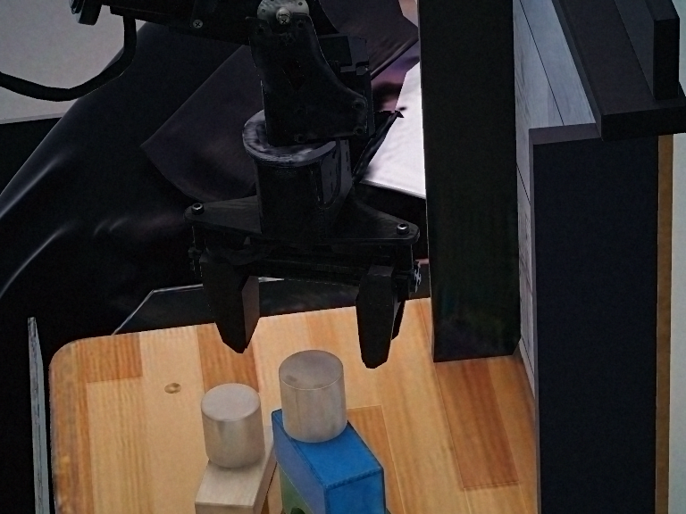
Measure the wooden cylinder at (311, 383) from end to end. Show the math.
Real size: about 4.1 cm
Edges: (309, 349), (316, 442)
Apparent size = sqrt((316 - 309)^2 + (442 - 349)^2) = 93 px
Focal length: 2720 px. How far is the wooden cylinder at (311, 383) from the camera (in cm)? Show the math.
Depth = focal length * real size / apparent size = 2720 * 4.1 / 93 = 119.9 cm
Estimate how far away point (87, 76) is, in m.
1.767
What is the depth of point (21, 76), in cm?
177.1
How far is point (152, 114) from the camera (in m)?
1.673
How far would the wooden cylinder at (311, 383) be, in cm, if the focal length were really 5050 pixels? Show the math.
Depth = focal length * real size / apparent size = 5050 * 4.1 / 93 = 222.6 cm
